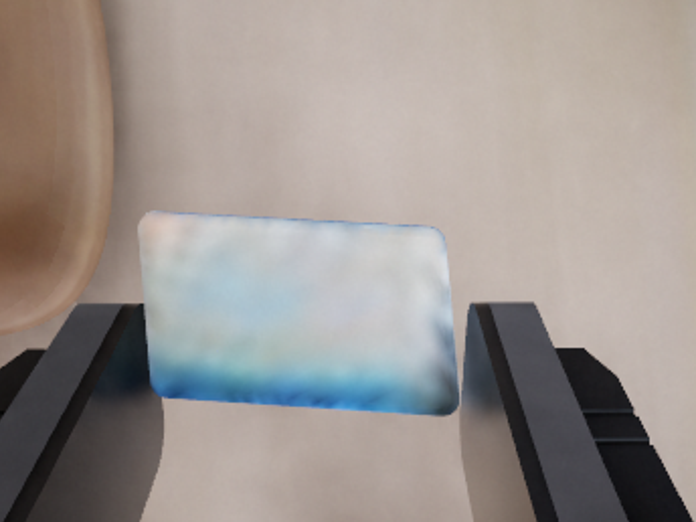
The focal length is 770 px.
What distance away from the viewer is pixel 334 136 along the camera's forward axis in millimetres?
221

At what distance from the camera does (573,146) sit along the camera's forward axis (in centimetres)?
21.9

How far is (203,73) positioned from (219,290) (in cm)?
15.1

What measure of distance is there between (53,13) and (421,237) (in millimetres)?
123

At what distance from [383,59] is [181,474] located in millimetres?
131

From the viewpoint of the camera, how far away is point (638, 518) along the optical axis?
0.06m

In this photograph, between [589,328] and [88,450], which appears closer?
[88,450]

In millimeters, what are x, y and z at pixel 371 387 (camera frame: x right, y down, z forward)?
(3, 14, 85)

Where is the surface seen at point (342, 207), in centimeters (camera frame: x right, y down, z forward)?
(-0.1, -1.5, 21.9)

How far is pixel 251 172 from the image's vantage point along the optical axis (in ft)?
0.72

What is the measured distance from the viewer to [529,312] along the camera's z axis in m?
0.08

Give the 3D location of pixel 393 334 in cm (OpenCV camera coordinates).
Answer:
(0.5, 0.8, 8.5)

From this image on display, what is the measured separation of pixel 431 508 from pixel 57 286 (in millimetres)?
116

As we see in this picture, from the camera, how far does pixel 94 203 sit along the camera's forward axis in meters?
0.18

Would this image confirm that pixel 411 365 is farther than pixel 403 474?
No

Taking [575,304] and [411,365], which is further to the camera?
[575,304]

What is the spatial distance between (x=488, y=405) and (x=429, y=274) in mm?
17

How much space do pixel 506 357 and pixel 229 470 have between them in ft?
0.52

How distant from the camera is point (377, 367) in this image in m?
0.09

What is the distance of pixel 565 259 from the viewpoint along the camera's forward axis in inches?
8.56

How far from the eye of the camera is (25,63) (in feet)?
0.54
